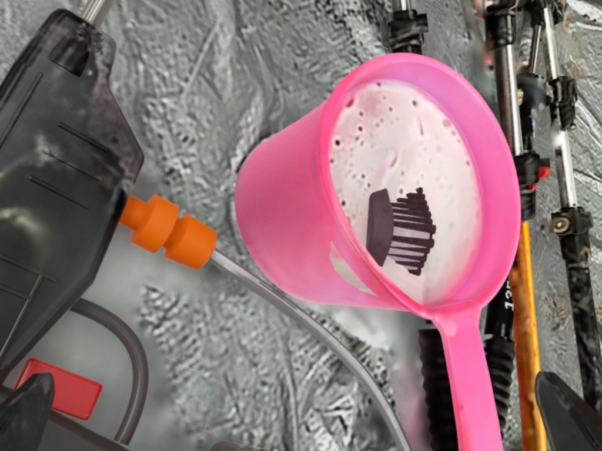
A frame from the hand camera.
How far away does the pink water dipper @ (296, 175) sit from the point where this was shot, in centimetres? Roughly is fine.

34 centimetres

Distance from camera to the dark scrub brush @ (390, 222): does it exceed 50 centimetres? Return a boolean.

false

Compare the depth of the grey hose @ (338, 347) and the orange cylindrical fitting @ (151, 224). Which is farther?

the grey hose

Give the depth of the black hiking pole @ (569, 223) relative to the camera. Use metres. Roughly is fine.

0.56 metres

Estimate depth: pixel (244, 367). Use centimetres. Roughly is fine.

39 centimetres

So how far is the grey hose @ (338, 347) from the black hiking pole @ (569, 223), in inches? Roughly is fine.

10 inches

